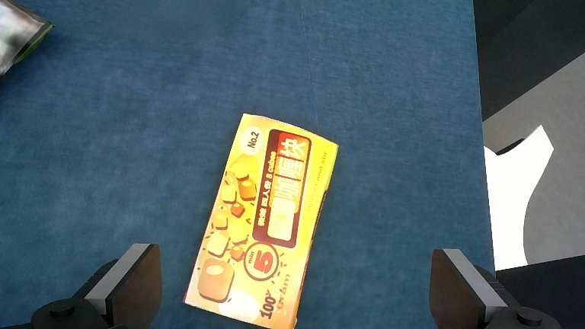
In its own frame, the gripper should go toward the spot at <64, 36> by nineteen centimetres left and nine centimetres up.
Pointing the fingers straight at the spot at <442, 122> calls for a shift of thirteen centimetres right and one centimetre up.
The camera sees the yellow food box @ <279, 211> at a depth of thirty-four centimetres.
The remaining forward travel before the fingers are even with the spot at <442, 122> is twenty-eight centimetres.
The spot at <468, 164> is located thirty-one centimetres from the end effector's fingertips.
